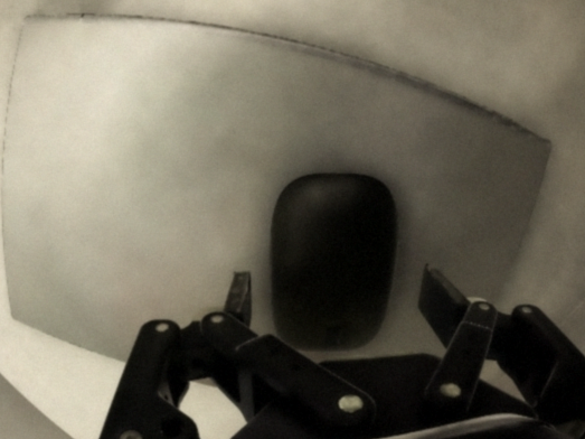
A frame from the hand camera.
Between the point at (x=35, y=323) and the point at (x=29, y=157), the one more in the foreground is the point at (x=29, y=157).
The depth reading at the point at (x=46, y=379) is 0.25 m.
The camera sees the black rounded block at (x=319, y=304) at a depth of 0.17 m.
